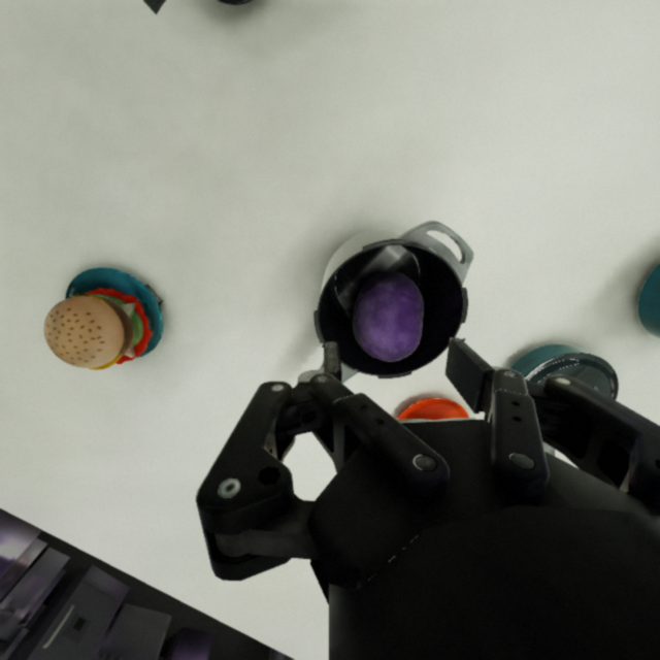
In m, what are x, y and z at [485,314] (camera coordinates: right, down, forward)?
(0.168, -0.017, 0.321)

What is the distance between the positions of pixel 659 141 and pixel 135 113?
0.465 m

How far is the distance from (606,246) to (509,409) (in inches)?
12.47

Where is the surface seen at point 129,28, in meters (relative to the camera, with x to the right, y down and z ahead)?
(-0.161, -0.242, 0.238)

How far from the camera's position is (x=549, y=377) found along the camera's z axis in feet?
0.402

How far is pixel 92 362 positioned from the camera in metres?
0.267

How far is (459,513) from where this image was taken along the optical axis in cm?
7.0

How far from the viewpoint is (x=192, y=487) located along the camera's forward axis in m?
0.403

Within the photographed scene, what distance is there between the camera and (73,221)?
287mm

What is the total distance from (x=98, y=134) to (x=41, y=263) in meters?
0.142

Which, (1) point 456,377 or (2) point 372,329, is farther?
(2) point 372,329

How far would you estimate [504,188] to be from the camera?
0.915 ft

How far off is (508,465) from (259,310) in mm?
278

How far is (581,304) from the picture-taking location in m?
0.318

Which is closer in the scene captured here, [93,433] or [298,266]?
[298,266]

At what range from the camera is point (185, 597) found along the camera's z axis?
19.00 inches

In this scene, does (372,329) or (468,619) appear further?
(372,329)

